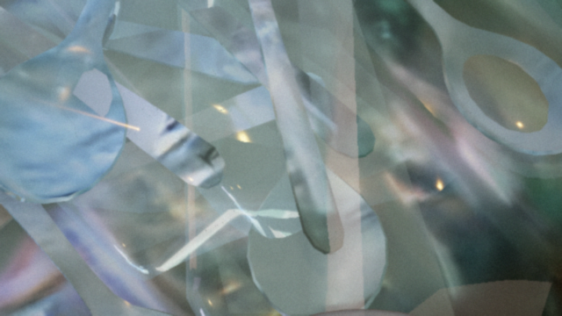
Input: Is the wrapped spoon @ x=328, y=34 in excess of 100 centimeters from the lens?
a. Yes
b. No
Output: b
Input: Give the depth of pixel x=477, y=121 relative to the camera.
a. 56.1 centimeters
b. 220.1 centimeters
c. 111.2 centimeters
d. 28.3 centimeters
Output: a
Input: depth from camera for pixel x=542, y=203
a. 505.7 centimeters
b. 55.4 centimeters
c. 115.8 centimeters
d. 242.0 centimeters
Output: b
